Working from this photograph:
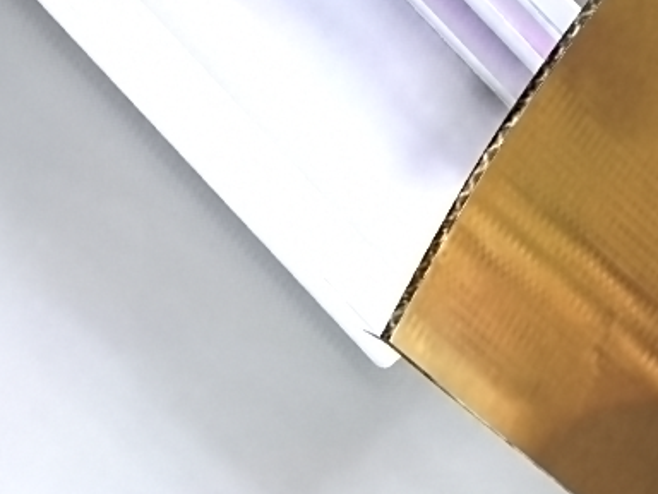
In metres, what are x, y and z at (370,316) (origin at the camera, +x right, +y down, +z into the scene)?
(0.011, 0.018, 1.094)

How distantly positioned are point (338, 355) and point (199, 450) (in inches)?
1.75

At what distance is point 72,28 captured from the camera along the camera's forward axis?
1134 mm

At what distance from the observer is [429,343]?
0.879m

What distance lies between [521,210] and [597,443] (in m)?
0.062

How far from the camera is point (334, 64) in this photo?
3.762ft

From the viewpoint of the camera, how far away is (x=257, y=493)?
113.5 cm

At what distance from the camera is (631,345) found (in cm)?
92.0

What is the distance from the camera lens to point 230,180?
110.1 centimetres

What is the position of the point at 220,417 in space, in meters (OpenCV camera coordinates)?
(-0.029, 0.045, 1.138)

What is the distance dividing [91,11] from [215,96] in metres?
0.039

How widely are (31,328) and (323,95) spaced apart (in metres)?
0.099

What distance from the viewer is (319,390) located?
1138 millimetres

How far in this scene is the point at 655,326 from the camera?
3.028 feet

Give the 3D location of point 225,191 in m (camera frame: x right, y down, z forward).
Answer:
(-0.027, -0.015, 1.126)

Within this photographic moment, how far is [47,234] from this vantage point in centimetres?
114.4
